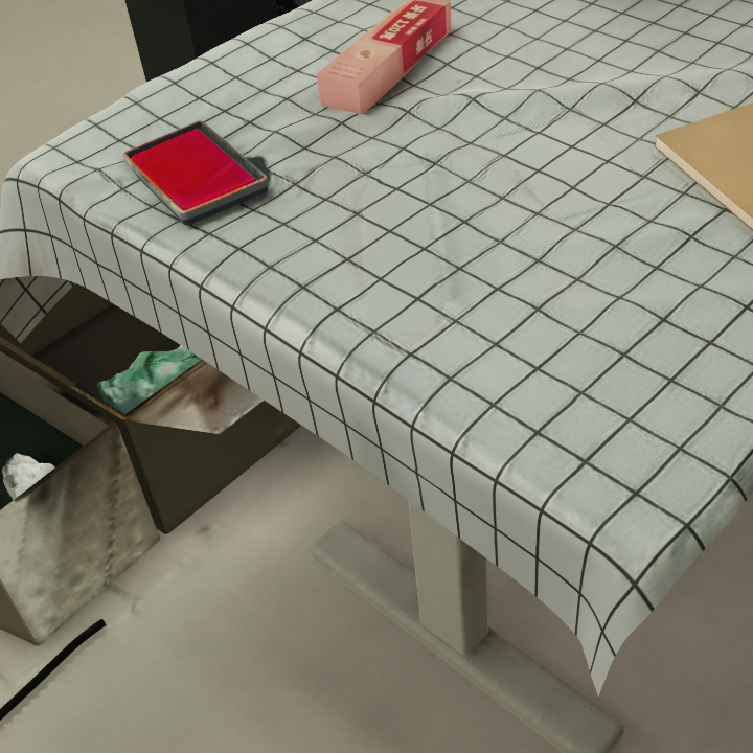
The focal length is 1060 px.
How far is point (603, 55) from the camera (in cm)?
104.8
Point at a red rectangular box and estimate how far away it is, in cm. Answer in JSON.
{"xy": [174, 160], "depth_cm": 93.8}
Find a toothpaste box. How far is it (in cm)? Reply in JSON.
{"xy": [383, 52], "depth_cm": 101.1}
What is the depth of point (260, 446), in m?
1.660
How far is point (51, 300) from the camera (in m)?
1.117
